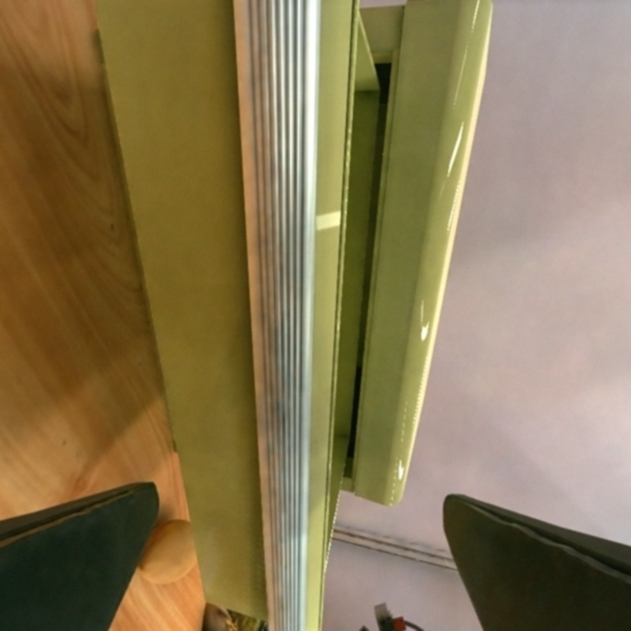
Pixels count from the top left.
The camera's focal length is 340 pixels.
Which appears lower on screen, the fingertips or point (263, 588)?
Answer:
point (263, 588)
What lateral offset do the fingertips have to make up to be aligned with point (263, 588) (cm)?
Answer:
left by 1.7 centimeters
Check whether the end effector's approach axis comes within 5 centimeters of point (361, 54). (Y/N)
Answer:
N
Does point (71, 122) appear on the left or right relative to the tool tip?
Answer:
left
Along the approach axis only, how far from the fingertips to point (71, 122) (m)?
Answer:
0.114 meters
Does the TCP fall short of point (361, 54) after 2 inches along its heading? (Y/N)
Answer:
Y
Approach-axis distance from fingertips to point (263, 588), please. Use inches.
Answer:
0.7 inches
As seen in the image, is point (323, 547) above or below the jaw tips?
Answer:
below
